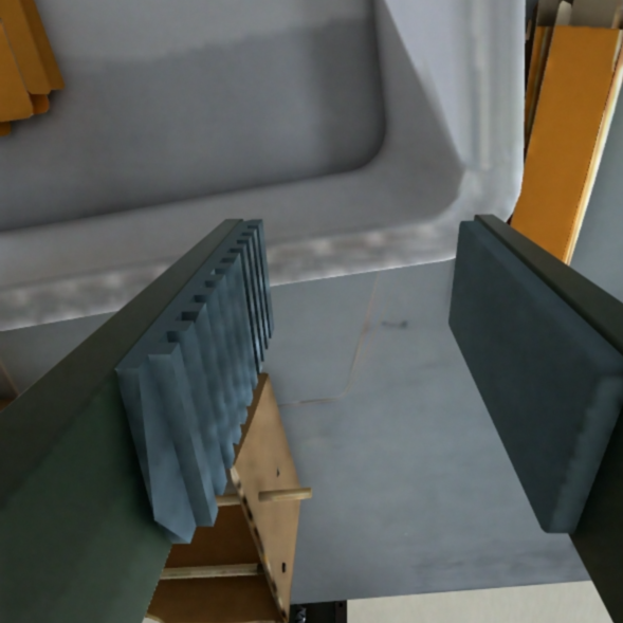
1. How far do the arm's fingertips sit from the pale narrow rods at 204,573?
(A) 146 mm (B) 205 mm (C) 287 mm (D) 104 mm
B
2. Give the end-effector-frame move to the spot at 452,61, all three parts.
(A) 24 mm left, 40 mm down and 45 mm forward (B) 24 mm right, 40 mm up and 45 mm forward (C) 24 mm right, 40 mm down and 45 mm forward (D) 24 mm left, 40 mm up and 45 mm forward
B
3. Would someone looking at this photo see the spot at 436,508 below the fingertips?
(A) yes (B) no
A
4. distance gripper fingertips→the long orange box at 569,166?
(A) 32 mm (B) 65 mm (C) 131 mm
C
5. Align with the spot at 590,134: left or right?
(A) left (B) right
B
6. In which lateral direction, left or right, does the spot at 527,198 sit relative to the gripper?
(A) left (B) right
B
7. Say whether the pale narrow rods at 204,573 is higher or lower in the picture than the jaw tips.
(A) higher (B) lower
B
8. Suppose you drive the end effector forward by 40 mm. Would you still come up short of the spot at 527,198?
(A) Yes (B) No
A
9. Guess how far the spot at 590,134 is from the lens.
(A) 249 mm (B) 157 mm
B
